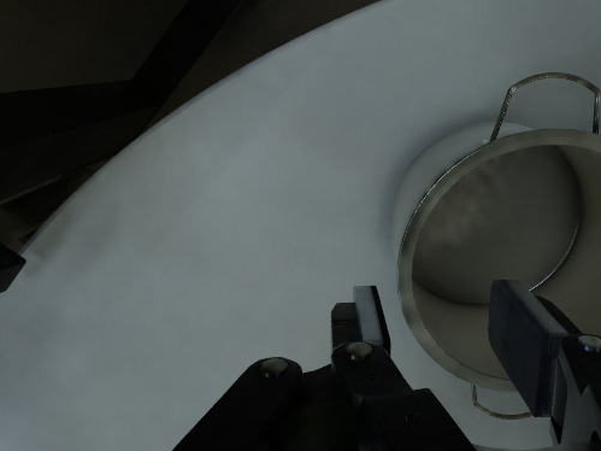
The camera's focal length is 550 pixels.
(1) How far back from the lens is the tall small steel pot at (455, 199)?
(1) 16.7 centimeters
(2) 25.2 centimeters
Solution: 2
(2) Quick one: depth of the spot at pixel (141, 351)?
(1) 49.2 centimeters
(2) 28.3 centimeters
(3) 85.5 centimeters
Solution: 2
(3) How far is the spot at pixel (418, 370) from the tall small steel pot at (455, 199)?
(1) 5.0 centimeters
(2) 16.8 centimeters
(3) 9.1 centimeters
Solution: 3
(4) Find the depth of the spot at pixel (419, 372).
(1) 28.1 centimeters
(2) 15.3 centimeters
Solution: 1
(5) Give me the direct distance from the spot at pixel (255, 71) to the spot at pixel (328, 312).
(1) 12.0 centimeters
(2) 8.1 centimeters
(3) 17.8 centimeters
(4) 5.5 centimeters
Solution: 1
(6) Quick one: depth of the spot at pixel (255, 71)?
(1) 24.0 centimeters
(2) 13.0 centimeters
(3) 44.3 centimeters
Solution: 1
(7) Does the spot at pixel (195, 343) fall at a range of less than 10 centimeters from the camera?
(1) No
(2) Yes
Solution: 1
